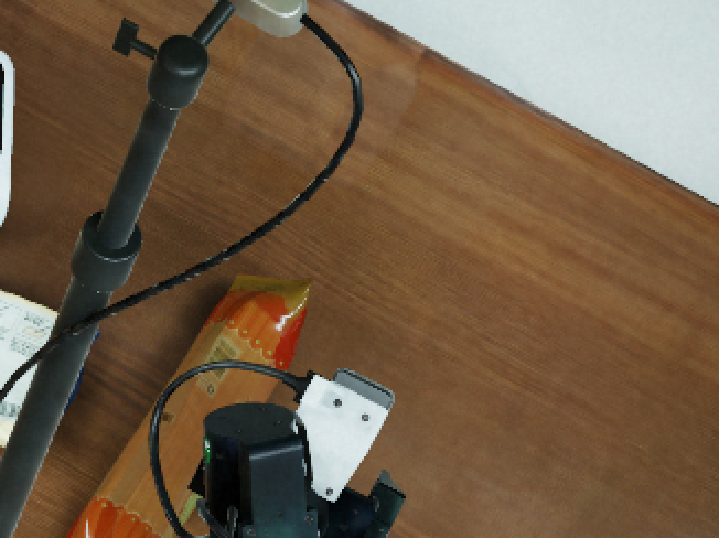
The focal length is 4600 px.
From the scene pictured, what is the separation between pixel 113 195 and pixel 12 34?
1007 mm

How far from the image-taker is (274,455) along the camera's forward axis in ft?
9.163

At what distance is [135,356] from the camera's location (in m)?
3.277

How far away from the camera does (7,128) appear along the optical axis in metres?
3.266

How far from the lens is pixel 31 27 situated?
3.410m

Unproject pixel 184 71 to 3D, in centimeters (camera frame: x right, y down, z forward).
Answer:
(-8.8, -9.9, 229.8)

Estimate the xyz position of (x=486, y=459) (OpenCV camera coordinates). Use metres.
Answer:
(0.091, 0.137, 3.305)

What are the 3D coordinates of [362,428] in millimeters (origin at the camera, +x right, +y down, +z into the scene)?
(2, 101, 2902)

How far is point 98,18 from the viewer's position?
135.01 inches

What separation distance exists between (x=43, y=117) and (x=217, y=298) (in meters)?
0.191

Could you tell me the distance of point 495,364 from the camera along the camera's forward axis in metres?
3.352

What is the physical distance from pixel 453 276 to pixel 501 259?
0.142ft

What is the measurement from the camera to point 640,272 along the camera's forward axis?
3.430 meters

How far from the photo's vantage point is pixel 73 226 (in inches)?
130.85

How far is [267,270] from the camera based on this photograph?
3.346m

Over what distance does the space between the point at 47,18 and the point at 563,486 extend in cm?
52.2
